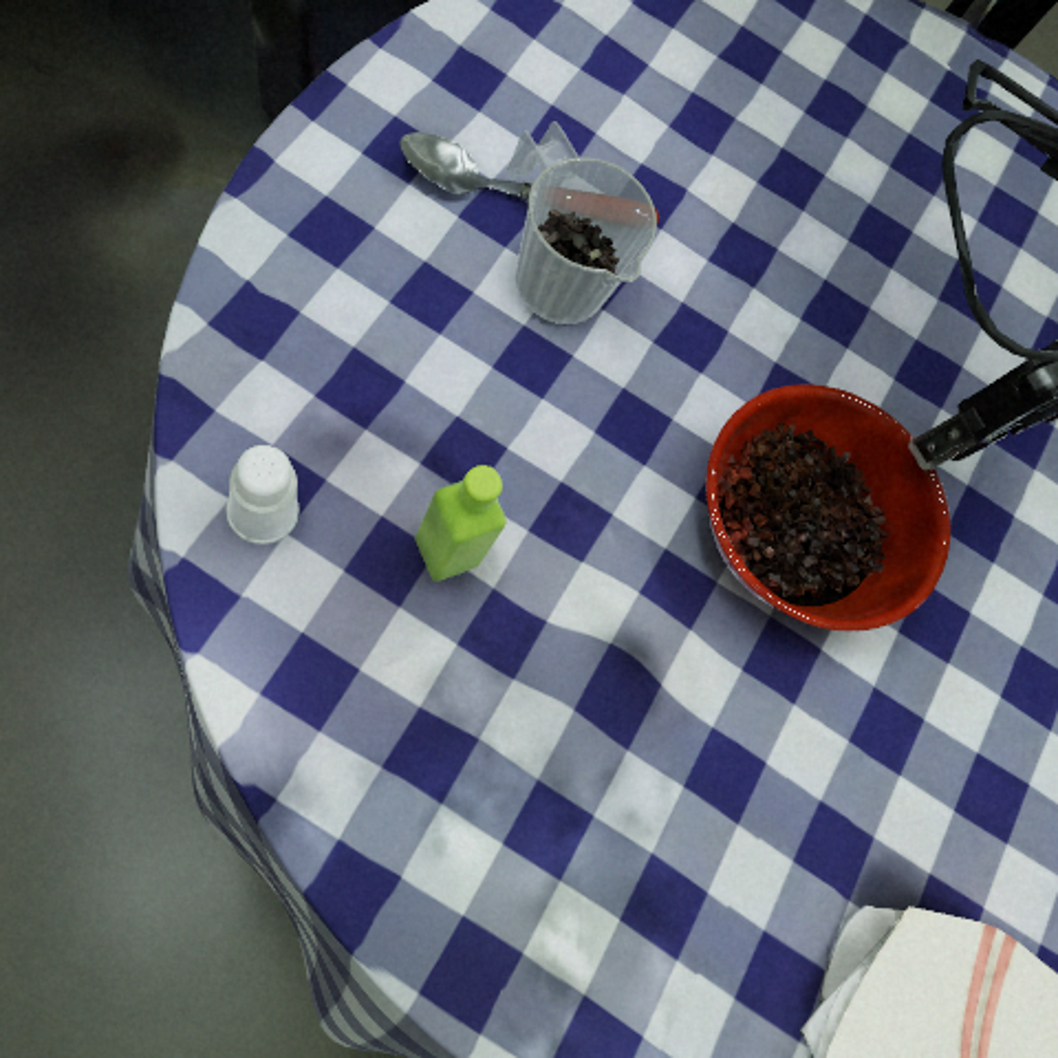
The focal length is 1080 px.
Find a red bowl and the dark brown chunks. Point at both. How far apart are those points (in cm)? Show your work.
Red bowl: at (847, 415), depth ≈ 71.3 cm
Dark brown chunks: at (748, 525), depth ≈ 68.8 cm
Gap in the image plane ≈ 10.2 cm
Depth gap = 71.3 - 68.8 = 2.5 cm
Straight-line distance = √(gap in the image plane² + depth gap²) = √(10.2² + 2.5²) = 10.5 cm
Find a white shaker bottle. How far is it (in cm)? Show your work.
Location: (258, 470)
Edges: (229, 494), (297, 494)
Apparent size = 297 - 229 = 68 px
True size ≈ 3.8 cm
Depth = focal length · true size / apparent size = 1080 · 3.8 / 68 = 60.4 cm
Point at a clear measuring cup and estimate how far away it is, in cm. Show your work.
Location: (549, 283)
Edges: (578, 156), (591, 317)
Apparent size = √((591 - 578)² + (317 - 156)²) = 162 px
True size ≈ 10.4 cm
Depth = focal length · true size / apparent size = 1080 · 10.4 / 162 = 69.3 cm
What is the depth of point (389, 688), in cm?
64.3
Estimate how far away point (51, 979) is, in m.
1.21
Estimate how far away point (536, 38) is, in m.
0.83
